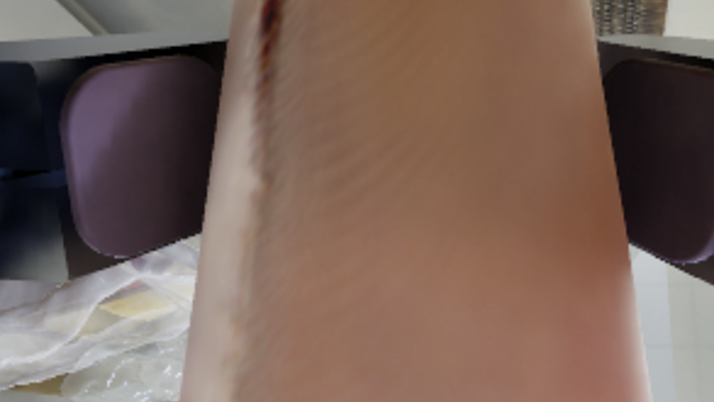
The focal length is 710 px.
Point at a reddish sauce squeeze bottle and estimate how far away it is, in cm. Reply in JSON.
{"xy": [393, 54], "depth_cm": 9.3}
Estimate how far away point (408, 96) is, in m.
0.09
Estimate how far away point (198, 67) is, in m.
0.12
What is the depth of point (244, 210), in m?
0.10
